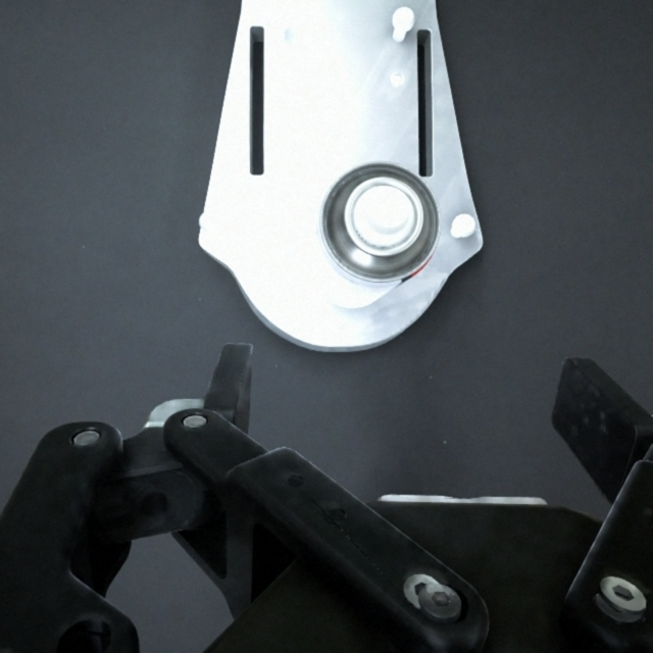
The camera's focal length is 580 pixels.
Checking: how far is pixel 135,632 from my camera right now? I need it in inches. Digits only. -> 2.8
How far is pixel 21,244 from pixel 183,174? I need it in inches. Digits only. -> 4.7
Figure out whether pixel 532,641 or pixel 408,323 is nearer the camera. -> pixel 532,641
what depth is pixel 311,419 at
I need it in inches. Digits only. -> 15.7
